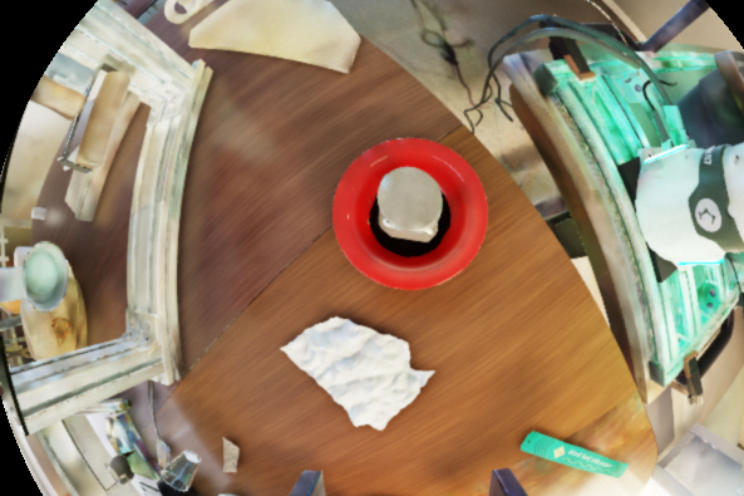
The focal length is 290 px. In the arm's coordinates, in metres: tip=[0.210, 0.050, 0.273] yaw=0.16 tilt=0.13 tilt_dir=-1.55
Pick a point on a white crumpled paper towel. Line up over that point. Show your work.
White crumpled paper towel: at (382, 373)
Where the gripper would land: (406, 345)
Offset right in the picture ≈ -0.027 m
Offset up in the picture ≈ -0.030 m
Picture right, in the arm's axes = (cos(yaw), sin(yaw)) = (cos(0.16), sin(0.16)) = (0.987, 0.159)
Picture up, in the arm's axes = (-sin(yaw), cos(yaw)) = (-0.159, 0.987)
Move = offset right × picture right + offset up × picture up = -0.027 × (0.987, 0.159) + (-0.030) × (-0.159, 0.987) = (-0.022, -0.034) m
New position = tip + move = (0.210, 0.050) + (-0.022, -0.034) = (0.188, 0.016) m
Length of the move = √((-0.022)² + (-0.034)²) = 0.040 m
Lined up to begin with (within 0.02 m)? 0.040 ≥ 0.02, so no
